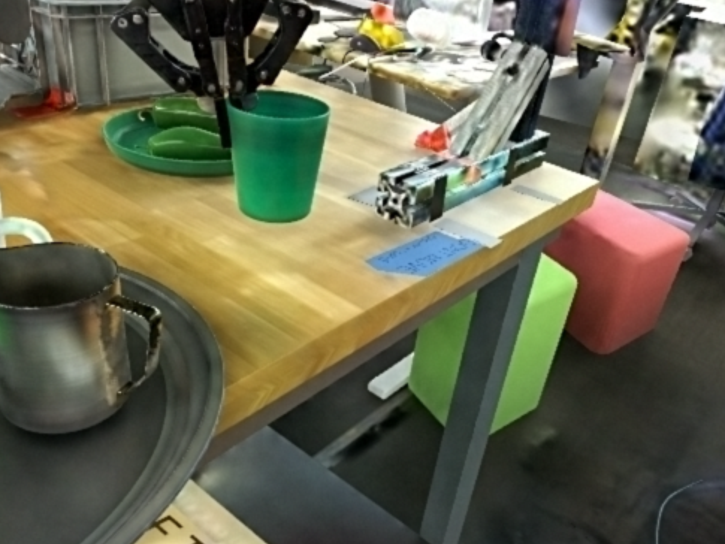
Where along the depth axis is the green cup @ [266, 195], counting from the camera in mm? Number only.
480
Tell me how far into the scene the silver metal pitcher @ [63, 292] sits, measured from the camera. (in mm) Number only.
372
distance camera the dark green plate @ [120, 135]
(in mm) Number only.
741
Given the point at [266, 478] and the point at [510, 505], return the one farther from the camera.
point at [510, 505]
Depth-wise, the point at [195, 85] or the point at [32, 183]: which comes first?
point at [195, 85]
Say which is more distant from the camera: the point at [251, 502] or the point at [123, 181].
point at [251, 502]
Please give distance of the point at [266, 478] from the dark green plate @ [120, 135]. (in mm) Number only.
653
